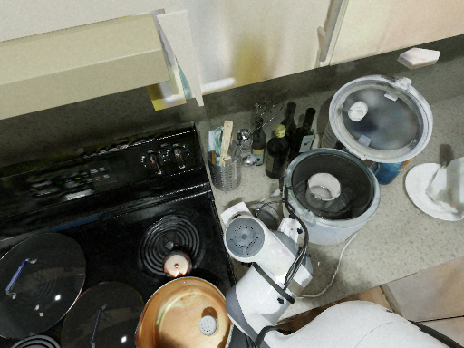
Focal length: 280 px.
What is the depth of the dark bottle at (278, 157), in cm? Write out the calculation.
Physical size ≈ 7.7 cm
Opposite edges: (265, 156), (288, 158)
Size in the image = √((288 - 265)² + (158 - 156)²) = 23 px
Distance = focal length × physical size / size in the image = 280 × 7.7 / 23 = 93.7 cm
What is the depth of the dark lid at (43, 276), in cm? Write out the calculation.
Physical size ≈ 30.1 cm
Opposite edges: (43, 233), (43, 331)
Size in the image = 331 - 233 = 98 px
Distance = focal length × physical size / size in the image = 280 × 30.1 / 98 = 86.0 cm
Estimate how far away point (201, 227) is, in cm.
96.7
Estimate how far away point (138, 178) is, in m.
0.87
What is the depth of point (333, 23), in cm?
41.3
